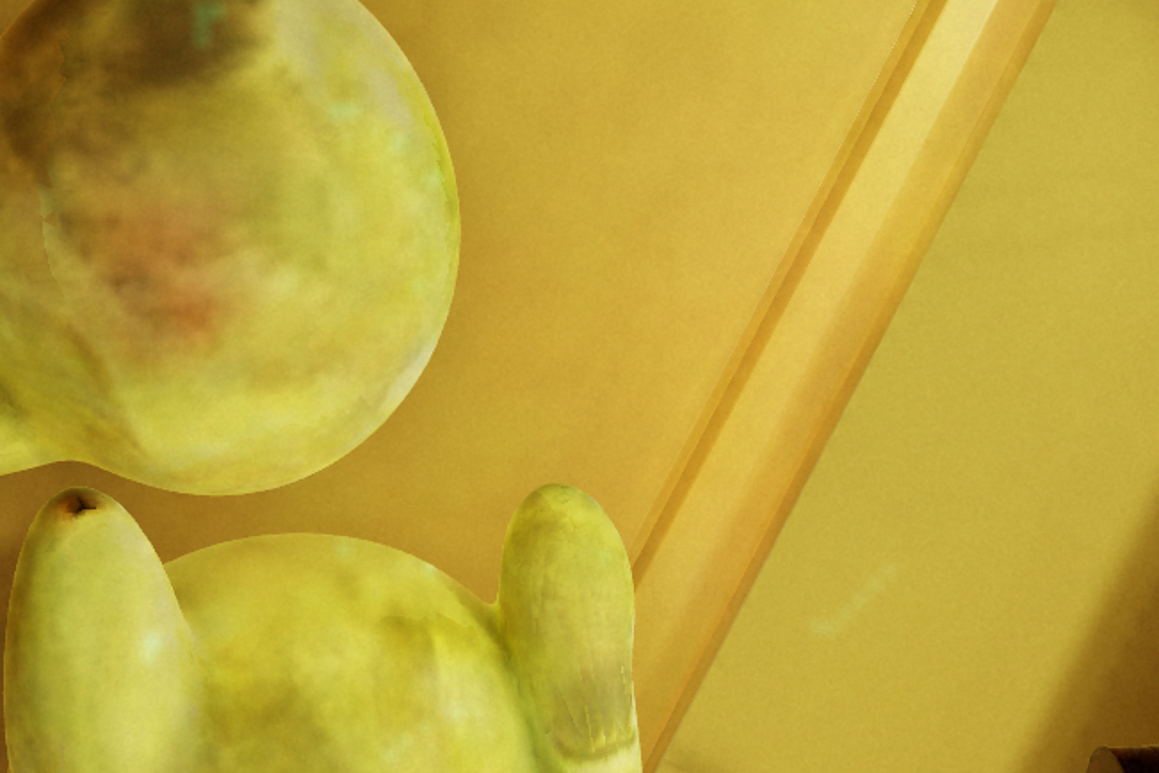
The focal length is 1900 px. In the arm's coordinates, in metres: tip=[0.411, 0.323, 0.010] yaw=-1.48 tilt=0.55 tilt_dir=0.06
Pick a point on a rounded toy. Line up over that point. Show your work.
Rounded toy: pixel (150, 114)
Spot straight below the gripper: (273, 571)
Error right in the picture ~ -0.009 m
Error up in the picture ~ 0.034 m
Picture right, in the arm's axes = (cos(yaw), sin(yaw)) = (cos(-1.48), sin(-1.48)) = (0.091, -0.996)
Picture up, in the arm's axes = (-sin(yaw), cos(yaw)) = (0.996, 0.091)
Move = error right * picture right + error up * picture up = -0.009 * (0.091, -0.996) + 0.034 * (0.996, 0.091) = (0.033, 0.012) m
Goal = tip + move = (0.411, 0.323) + (0.033, 0.012) = (0.444, 0.335) m
Distance to move = sqrt(0.033**2 + 0.012**2) = 0.035 m
Already lined up (within 0.02 m)? 0.035 >= 0.02, so no
